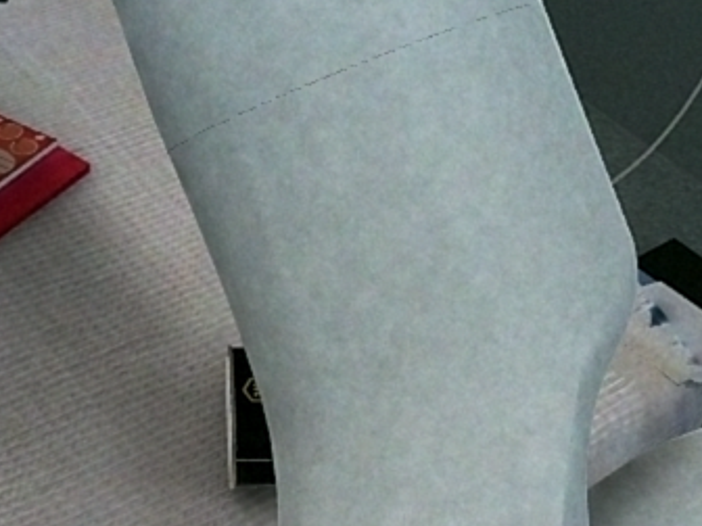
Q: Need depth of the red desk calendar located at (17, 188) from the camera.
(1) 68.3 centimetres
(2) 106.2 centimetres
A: (2)
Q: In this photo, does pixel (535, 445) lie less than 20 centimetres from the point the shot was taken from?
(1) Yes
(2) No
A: (2)
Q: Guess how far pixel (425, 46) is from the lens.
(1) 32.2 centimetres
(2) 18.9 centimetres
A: (1)
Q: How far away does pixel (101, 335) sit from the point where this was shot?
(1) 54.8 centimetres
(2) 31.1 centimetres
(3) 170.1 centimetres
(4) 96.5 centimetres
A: (4)
